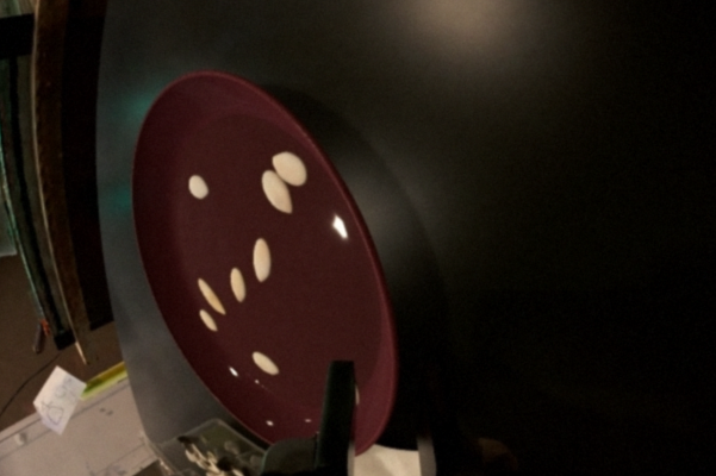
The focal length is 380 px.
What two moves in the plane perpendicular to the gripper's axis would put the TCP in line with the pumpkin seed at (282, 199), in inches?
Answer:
1.4 left; 1.6 up
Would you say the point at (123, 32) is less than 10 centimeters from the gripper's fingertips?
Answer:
No.
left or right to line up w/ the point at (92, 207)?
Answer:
left
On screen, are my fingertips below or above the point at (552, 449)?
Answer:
Above.
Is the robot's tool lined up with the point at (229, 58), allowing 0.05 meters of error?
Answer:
No.
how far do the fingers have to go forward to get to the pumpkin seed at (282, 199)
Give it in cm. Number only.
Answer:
5.1
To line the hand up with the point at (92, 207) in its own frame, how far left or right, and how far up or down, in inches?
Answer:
13.2 left; 0.7 down
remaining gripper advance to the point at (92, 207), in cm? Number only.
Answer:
27.5
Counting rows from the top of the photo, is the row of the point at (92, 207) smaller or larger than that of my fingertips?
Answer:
Smaller.
